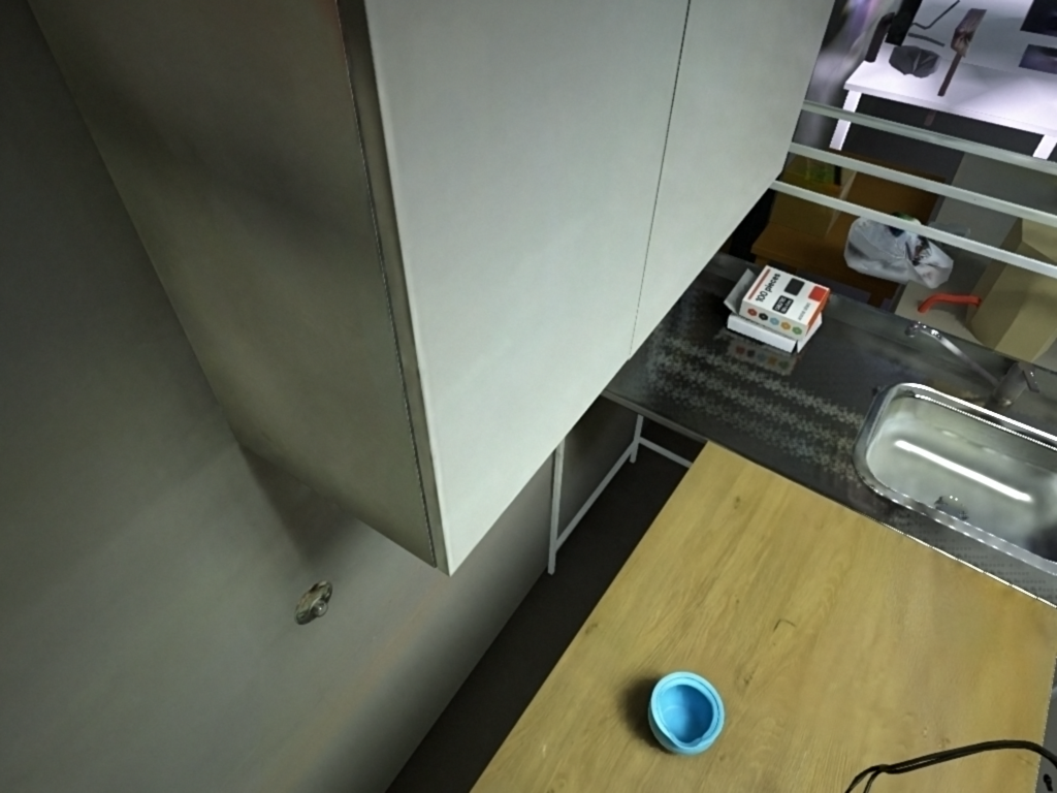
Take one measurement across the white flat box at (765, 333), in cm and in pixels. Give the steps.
Physical span ≈ 16.6 cm
Opposite edges: (727, 318), (794, 345)
Span in pixels = √((794 − 727)² + (345 − 318)²) = 72 px
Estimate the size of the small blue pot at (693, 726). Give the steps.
Physical span ≈ 10.5 cm
Opposite edges: (648, 713), (723, 713)
Span in pixels = 723 − 648 = 75 px
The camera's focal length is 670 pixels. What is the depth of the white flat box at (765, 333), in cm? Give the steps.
Distance from the camera = focal length × physical span ÷ span in pixels = 670 × 16.6 ÷ 72 = 154.5 cm
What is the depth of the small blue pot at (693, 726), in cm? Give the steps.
Distance from the camera = focal length × physical span ÷ span in pixels = 670 × 10.5 ÷ 75 = 93.8 cm
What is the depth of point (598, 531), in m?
2.295
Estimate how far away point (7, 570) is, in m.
0.595
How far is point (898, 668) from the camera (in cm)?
106.0
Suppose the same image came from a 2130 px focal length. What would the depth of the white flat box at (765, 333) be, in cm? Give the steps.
Distance from the camera = focal length × physical span ÷ span in pixels = 2130 × 16.6 ÷ 72 = 491.1 cm
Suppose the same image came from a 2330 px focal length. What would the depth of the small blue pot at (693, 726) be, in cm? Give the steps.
Distance from the camera = focal length × physical span ÷ span in pixels = 2330 × 10.5 ÷ 75 = 326.2 cm
